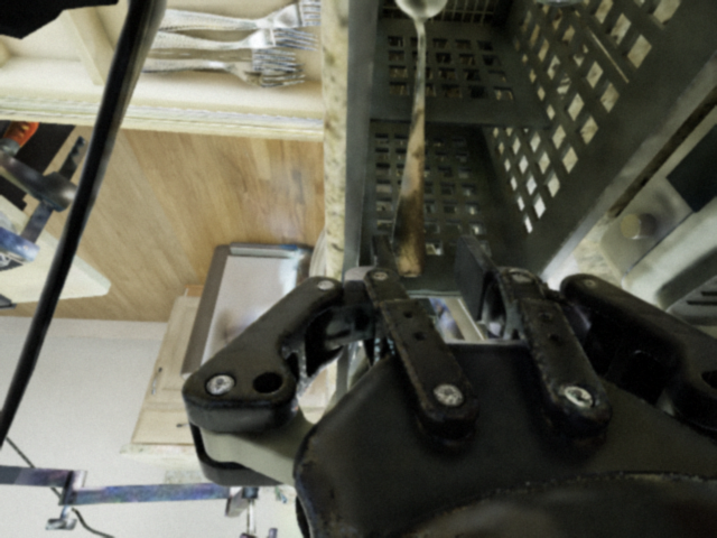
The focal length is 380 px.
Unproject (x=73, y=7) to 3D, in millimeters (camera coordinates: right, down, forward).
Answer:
(-45, -42, 60)

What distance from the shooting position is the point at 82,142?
0.632 m

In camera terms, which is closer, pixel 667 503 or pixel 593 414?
pixel 667 503

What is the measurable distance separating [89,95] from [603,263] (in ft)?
1.767

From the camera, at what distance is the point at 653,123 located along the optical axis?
11.2 cm

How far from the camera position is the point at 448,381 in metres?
0.077

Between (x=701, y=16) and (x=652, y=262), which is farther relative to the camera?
(x=652, y=262)

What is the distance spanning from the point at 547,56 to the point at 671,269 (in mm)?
214

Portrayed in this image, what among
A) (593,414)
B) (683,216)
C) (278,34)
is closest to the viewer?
(593,414)

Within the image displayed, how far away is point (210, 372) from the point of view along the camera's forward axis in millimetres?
84

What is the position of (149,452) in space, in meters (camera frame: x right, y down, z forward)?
(-0.911, 0.799, 1.650)

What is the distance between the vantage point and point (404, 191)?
16.5 centimetres

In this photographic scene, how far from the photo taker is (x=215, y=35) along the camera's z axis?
33.7 cm

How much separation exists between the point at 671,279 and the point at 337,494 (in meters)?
0.345

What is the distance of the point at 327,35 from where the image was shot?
229mm

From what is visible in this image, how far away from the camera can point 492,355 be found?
94mm

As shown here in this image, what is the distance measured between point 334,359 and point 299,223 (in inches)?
65.87
